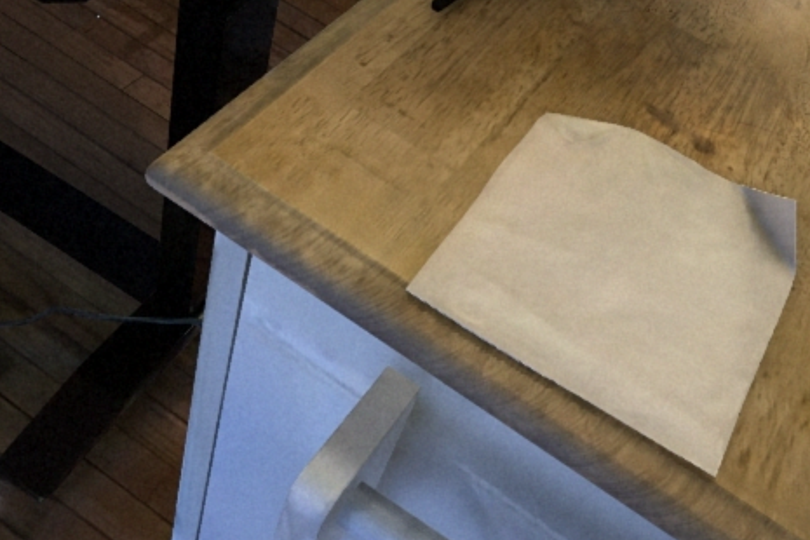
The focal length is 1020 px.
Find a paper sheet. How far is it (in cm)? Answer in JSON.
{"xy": [631, 281], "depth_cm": 46.0}
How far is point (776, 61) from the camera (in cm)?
61.0
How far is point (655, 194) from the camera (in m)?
0.504
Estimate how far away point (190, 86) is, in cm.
101.7
